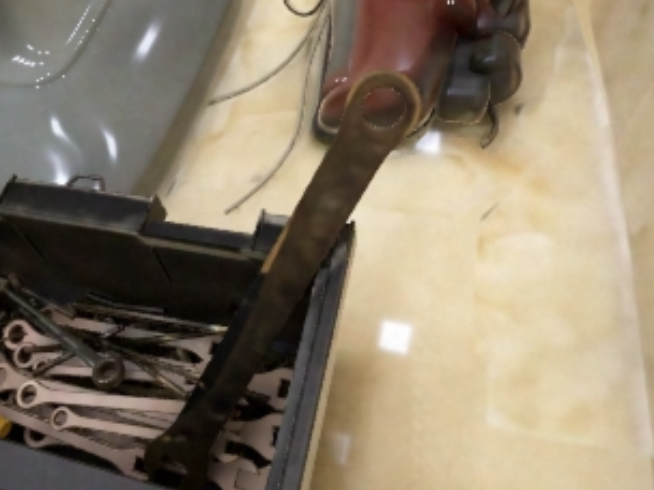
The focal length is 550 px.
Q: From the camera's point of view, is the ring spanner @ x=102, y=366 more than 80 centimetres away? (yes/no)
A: No
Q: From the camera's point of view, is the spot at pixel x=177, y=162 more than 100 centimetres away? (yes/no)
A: No
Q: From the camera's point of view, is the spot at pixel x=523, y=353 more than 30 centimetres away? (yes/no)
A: Yes
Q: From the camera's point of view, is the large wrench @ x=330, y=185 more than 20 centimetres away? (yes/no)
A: Yes
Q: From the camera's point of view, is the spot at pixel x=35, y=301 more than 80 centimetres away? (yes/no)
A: No
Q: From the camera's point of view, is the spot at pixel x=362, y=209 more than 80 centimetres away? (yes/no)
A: No
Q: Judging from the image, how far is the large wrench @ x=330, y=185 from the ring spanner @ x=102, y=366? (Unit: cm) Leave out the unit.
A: 19
